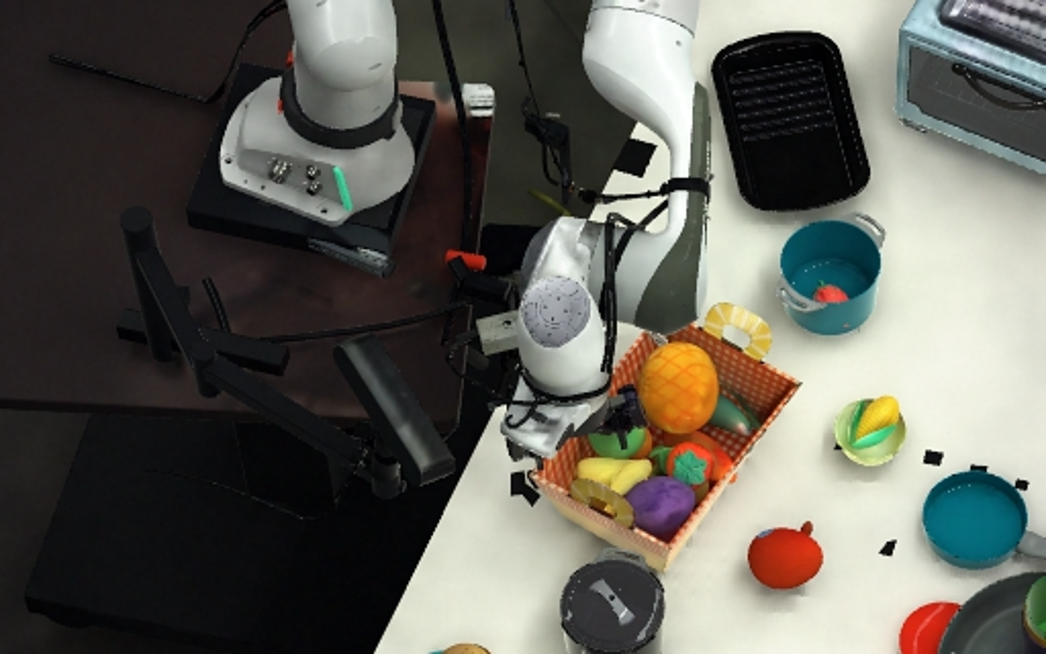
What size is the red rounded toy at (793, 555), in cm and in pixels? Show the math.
True size ≈ 7.9 cm
Opposite edges: (750, 566), (821, 548)
Apparent size = √((821 − 750)² + (566 − 548)²) = 73 px
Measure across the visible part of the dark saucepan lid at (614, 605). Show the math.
True size ≈ 11.1 cm
Opposite edges: (559, 605), (663, 605)
Apparent size = 663 − 559 = 104 px
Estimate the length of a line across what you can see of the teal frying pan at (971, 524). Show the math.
True size ≈ 11.5 cm
Opposite edges: (923, 529), (1027, 511)
Apparent size = √((1027 − 923)² + (529 − 511)²) = 106 px
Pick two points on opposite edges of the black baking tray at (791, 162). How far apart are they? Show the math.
True size ≈ 15.4 cm
Opposite edges: (727, 136), (853, 105)
Apparent size = √((853 − 727)² + (136 − 105)²) = 130 px
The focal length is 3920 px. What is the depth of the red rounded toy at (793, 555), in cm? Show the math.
Depth = focal length × true size / apparent size = 3920 × 7.9 / 73 = 424.2 cm
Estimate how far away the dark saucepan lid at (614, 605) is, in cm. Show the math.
Depth = focal length × true size / apparent size = 3920 × 11.1 / 104 = 418.4 cm
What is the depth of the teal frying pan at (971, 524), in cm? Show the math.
Depth = focal length × true size / apparent size = 3920 × 11.5 / 106 = 425.3 cm
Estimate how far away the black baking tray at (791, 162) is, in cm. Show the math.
Depth = focal length × true size / apparent size = 3920 × 15.4 / 130 = 464.4 cm
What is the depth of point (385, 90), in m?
4.368
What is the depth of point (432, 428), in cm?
393.0
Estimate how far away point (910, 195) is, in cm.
454.6
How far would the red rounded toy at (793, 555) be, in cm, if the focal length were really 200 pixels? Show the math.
Depth = focal length × true size / apparent size = 200 × 7.9 / 73 = 21.6 cm
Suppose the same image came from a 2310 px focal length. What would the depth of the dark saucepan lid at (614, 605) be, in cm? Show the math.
Depth = focal length × true size / apparent size = 2310 × 11.1 / 104 = 246.5 cm
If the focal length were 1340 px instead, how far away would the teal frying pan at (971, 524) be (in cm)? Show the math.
Depth = focal length × true size / apparent size = 1340 × 11.5 / 106 = 145.4 cm
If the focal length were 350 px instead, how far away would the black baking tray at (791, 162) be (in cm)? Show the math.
Depth = focal length × true size / apparent size = 350 × 15.4 / 130 = 41.5 cm
